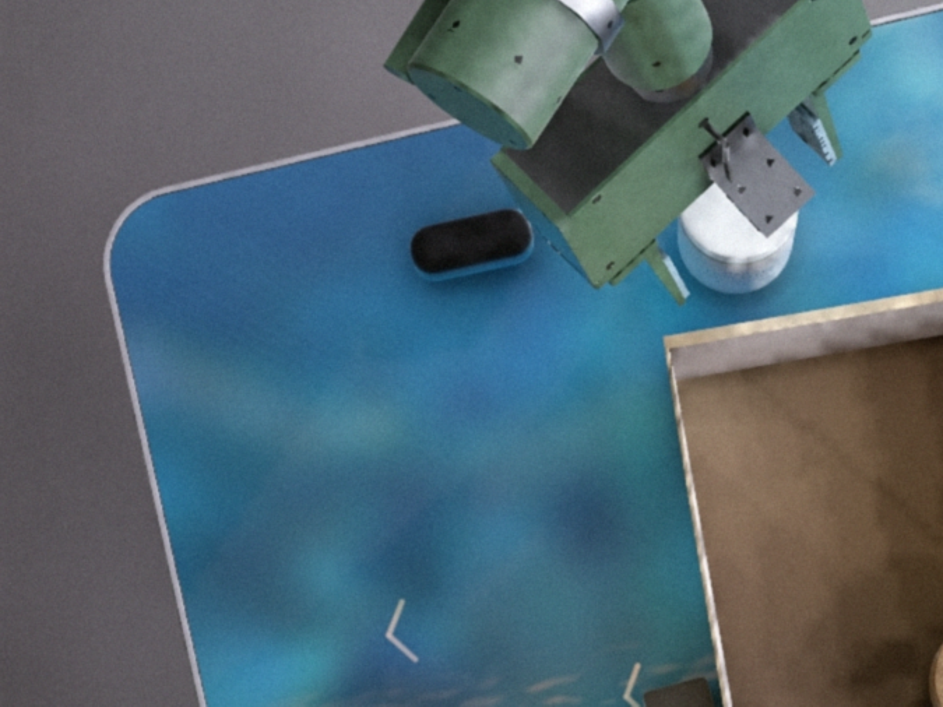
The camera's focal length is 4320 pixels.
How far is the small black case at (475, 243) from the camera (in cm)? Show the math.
Physical span ~ 5.4 cm
Edges: (410, 258), (531, 231)
Span in the image = sqrt((531 - 410)**2 + (258 - 231)**2) = 124 px
Depth = focal length * physical span / span in the image = 4320 * 5.4 / 124 = 188.1 cm
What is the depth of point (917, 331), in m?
1.88
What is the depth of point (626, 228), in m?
1.71
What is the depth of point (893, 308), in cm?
179.4
